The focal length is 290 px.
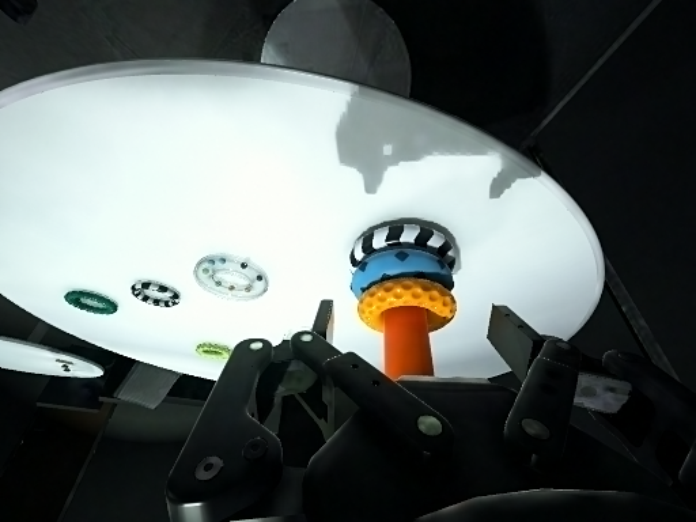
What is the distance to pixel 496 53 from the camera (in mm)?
1044

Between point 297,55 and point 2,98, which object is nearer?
point 2,98

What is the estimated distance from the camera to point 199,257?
1.070 ft

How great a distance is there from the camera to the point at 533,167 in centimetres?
21.0

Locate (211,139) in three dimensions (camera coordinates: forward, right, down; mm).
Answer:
(205, -98, -87)

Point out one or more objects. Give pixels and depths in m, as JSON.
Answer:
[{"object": "dark green ring", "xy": [78, 294], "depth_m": 0.400}, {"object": "transparent ring", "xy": [223, 264], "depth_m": 0.302}, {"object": "lime green ring", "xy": [199, 347], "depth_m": 0.562}, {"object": "blue ring", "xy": [385, 261], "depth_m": 0.241}, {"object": "yellow orange ring", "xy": [434, 295], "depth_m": 0.231}]

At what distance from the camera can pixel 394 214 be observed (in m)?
0.255

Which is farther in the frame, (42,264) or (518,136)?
(518,136)

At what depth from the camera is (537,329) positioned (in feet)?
1.432

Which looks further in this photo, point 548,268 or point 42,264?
point 42,264

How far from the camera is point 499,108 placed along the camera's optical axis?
119.9cm

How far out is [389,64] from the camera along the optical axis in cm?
107.7

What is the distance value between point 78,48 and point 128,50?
19.4 cm

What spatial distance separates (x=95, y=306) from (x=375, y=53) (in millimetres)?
1145

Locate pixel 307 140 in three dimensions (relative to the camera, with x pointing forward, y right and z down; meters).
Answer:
(0.202, -0.028, -0.085)

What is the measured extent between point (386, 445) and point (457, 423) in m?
0.021

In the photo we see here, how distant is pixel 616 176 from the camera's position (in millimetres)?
914

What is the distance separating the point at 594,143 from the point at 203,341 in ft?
4.479
